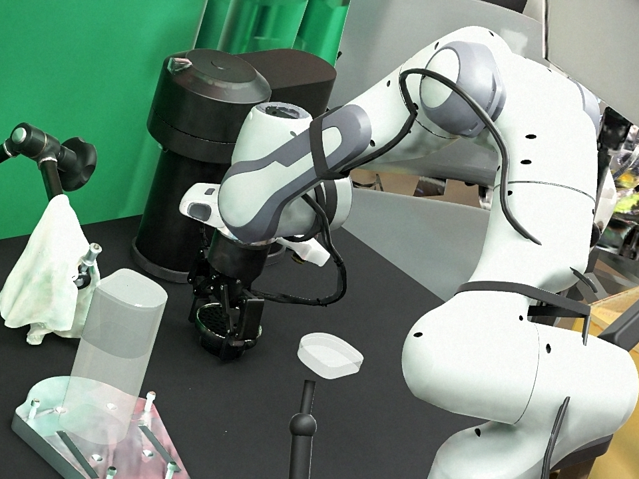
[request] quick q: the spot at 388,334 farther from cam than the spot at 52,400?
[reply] yes
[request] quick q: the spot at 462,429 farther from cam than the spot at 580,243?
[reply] yes
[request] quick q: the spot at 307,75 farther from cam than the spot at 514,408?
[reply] yes
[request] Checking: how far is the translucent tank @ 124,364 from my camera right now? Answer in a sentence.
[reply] The depth is 2.83 metres.
